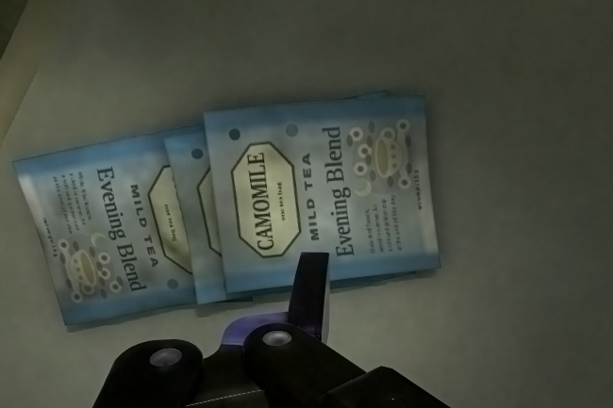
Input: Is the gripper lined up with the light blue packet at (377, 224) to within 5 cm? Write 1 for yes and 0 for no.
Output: 1
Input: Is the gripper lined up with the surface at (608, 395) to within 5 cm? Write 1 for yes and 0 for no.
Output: 0
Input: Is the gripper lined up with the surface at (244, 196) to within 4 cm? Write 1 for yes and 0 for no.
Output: 0
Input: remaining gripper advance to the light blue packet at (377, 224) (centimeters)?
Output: Roughly 5 cm ahead of the tips.
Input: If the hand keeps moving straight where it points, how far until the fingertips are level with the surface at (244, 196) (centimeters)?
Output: 5 cm forward.
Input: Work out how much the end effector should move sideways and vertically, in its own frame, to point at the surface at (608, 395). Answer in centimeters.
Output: Go 6 cm right and 8 cm down.
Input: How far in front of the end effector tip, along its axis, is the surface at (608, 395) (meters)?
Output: Looks like 0.06 m.
